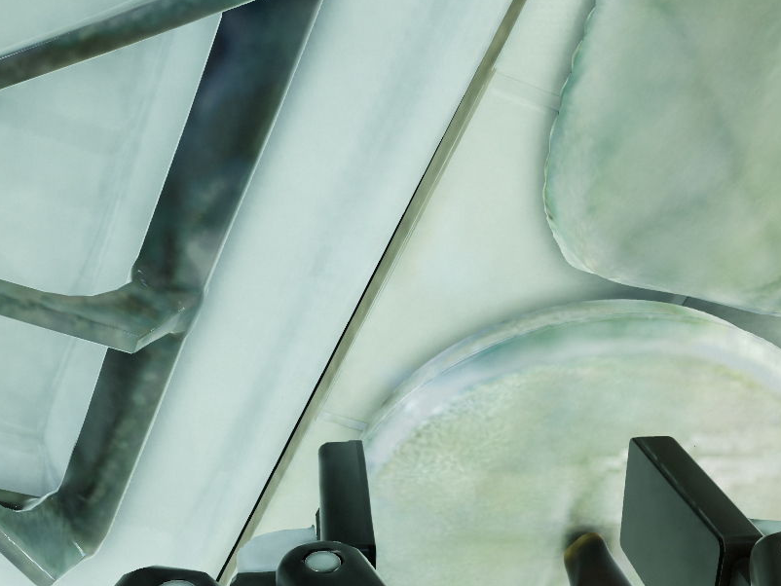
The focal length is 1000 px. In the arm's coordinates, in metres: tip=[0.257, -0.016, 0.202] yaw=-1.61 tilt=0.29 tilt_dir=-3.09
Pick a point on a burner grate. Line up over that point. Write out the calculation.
Burner grate: at (276, 5)
Spot straight below the gripper: (410, 189)
Gap right in the image ≈ -0.034 m
Gap up in the image ≈ 0.048 m
Image right, in the arm's axes = (cos(yaw), sin(yaw)) = (cos(-1.61), sin(-1.61)) = (-0.039, -0.999)
Image up, in the arm's axes = (-sin(yaw), cos(yaw)) = (0.999, -0.039)
Move = gap right · image right + gap up · image up = -0.034 · (-0.039, -0.999) + 0.048 · (0.999, -0.039) = (0.049, 0.032) m
Goal = tip + move = (0.257, -0.016) + (0.049, 0.032) = (0.306, 0.016) m
Distance to move = √(0.049² + 0.032²) = 0.059 m
Lined up before the move (within 0.02 m)? 0.059 ≥ 0.02, so no
